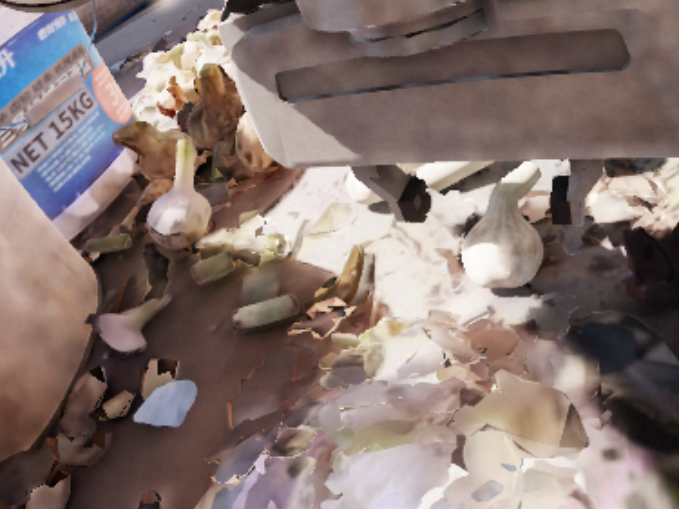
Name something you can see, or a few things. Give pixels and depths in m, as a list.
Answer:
- pale blue scrap (171, 412): 0.284 m
- white garlic bulb (484, 249): 0.228 m
- small bulb (178, 218): 0.382 m

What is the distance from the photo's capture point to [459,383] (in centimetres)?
19.7

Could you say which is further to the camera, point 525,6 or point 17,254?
point 17,254

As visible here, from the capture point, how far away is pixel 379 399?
19.3cm

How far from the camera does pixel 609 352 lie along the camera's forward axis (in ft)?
0.609

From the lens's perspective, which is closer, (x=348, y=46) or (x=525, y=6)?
(x=525, y=6)

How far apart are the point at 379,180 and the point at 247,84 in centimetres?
7.9

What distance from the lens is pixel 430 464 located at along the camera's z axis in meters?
0.144

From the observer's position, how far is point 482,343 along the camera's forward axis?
0.699ft

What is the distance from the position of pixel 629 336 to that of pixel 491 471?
10.1cm

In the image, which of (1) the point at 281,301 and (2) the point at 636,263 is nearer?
(2) the point at 636,263

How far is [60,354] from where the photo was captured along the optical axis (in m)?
0.346

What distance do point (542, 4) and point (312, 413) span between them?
6.78 inches

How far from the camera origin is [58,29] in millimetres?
451

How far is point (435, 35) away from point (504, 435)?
132mm

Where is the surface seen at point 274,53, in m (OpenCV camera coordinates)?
(-0.028, -0.081, 0.185)

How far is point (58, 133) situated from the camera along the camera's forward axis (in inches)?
18.46

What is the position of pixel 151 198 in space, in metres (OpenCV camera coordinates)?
(-0.185, -0.051, 0.447)
